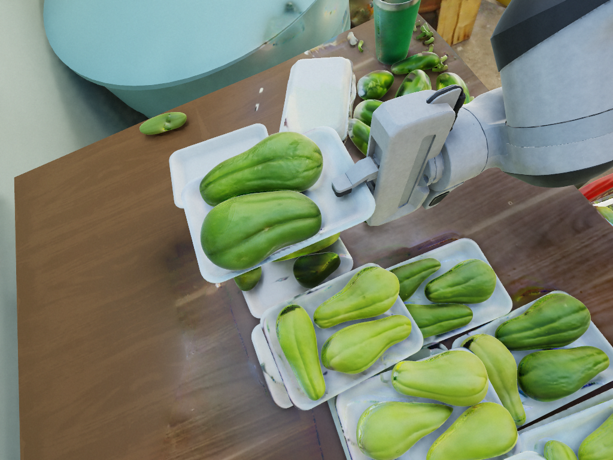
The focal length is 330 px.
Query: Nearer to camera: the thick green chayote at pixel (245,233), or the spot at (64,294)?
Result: thick green chayote at pixel (245,233)
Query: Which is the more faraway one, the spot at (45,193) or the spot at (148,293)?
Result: spot at (45,193)
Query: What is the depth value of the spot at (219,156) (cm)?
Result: 65.2
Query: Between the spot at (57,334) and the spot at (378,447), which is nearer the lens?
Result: spot at (378,447)
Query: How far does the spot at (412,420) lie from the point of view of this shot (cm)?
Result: 40.6
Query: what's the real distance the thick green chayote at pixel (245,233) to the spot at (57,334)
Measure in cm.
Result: 56.3
